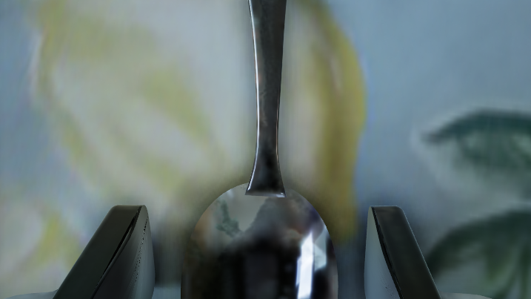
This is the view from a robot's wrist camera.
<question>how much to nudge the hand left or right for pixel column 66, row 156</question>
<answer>0.044 meters left</answer>
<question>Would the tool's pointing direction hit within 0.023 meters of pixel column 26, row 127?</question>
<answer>no</answer>
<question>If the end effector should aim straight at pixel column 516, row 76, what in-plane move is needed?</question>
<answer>0.059 meters right, then 0.032 meters up</answer>
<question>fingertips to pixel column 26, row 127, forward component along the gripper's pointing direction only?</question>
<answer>around 0.013 meters</answer>
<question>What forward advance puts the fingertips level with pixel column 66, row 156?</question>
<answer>around 0.010 meters</answer>
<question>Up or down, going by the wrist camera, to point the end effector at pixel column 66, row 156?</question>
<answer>up</answer>
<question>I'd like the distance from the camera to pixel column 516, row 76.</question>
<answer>around 0.118 meters</answer>
